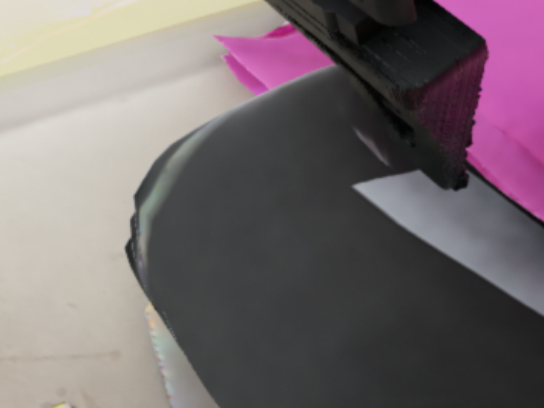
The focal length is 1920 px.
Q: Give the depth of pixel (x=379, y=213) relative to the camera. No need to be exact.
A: 48 cm
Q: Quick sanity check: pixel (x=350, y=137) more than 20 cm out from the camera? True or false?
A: true
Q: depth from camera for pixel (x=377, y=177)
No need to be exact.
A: 49 cm
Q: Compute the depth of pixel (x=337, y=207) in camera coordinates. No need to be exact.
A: 48 cm
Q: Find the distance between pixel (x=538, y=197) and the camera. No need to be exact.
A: 46 cm
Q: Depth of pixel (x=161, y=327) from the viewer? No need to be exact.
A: 51 cm
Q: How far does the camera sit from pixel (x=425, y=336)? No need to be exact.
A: 46 cm
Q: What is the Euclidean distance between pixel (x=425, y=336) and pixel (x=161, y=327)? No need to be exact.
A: 9 cm
